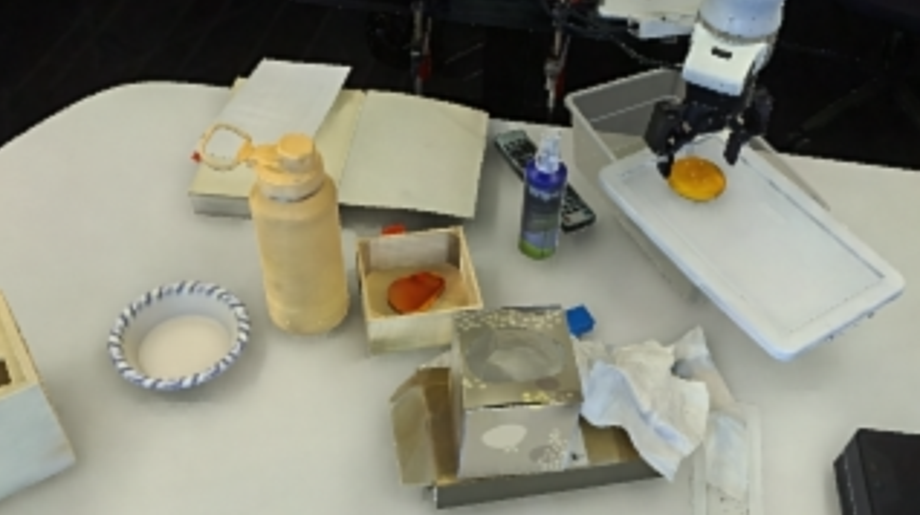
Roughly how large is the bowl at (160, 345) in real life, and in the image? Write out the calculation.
True span ≈ 14.9 cm
Edges: (110, 352), (248, 317)
Span in the image = sqrt((248 - 110)^2 + (352 - 317)^2) = 142 px
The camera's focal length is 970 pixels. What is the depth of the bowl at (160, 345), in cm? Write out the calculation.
Distance from the camera = focal length * true span / span in the image = 970 * 14.9 / 142 = 101.8 cm
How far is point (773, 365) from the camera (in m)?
1.153
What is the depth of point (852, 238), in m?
1.139
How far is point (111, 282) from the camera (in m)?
1.175
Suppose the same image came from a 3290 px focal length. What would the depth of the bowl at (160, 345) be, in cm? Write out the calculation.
Distance from the camera = focal length * true span / span in the image = 3290 * 14.9 / 142 = 345.2 cm
